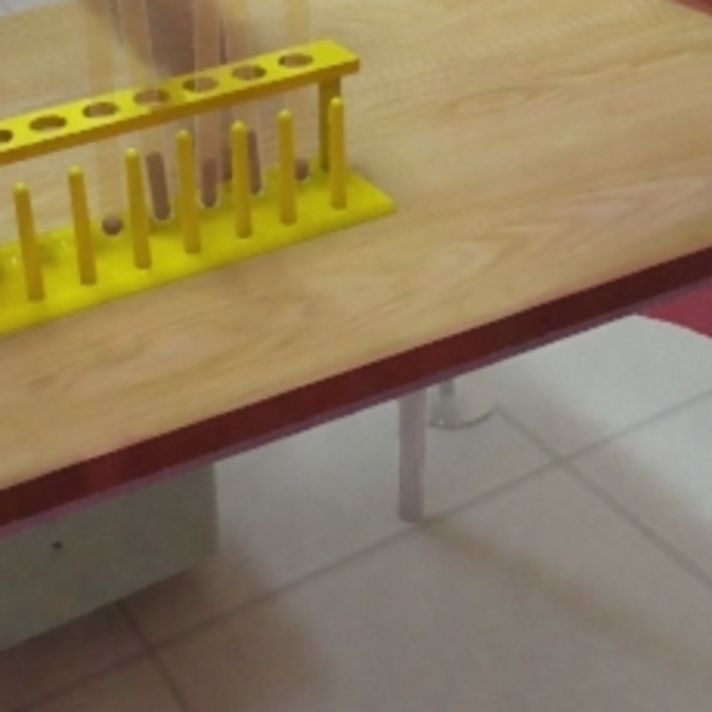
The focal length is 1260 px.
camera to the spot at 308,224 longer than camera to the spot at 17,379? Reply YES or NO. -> YES
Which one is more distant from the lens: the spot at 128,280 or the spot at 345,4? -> spot at 345,4
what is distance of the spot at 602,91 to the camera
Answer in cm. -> 92.2
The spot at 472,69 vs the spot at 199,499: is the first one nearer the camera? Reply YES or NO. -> YES
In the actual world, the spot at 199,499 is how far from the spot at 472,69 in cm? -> 65.6
